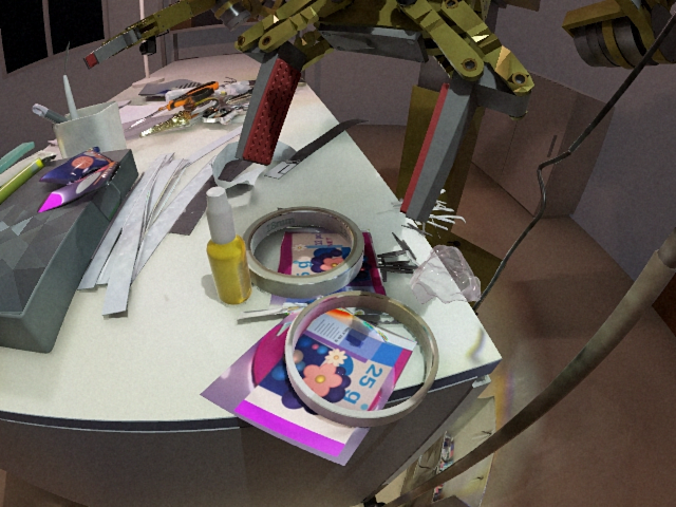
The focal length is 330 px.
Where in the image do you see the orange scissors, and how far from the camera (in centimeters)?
(195,92), 52.2 centimeters

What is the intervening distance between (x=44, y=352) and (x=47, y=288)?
0.044 m

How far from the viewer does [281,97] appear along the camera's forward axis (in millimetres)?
160

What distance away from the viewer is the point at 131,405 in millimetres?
144

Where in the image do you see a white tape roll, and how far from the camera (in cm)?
(394, 415), 14.4 cm

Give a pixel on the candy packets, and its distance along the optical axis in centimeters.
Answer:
(79, 163), 25.0 centimeters

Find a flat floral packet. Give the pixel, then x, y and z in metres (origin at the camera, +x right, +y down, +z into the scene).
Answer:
[246, 382], at (-0.050, 0.071, 0.165)

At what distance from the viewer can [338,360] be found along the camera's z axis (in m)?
0.180

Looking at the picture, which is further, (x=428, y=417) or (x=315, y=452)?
(x=428, y=417)

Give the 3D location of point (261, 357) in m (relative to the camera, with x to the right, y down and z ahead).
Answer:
(-0.044, 0.060, 0.178)

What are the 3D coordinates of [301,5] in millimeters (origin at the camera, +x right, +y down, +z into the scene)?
(-18, -125, 132)

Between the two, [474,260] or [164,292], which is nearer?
[164,292]

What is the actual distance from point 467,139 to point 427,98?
133mm

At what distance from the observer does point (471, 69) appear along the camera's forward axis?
0.334 ft

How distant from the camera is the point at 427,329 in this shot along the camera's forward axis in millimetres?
184

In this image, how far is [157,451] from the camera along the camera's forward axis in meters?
0.169

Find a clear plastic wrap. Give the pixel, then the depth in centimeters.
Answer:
(445, 275), 20.3 centimeters

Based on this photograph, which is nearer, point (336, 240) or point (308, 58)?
point (308, 58)

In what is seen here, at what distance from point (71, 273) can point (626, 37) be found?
1.965ft

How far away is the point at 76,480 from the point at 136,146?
47.3 centimetres

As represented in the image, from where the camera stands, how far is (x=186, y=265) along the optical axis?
0.234 meters

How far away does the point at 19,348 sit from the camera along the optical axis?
0.147 m
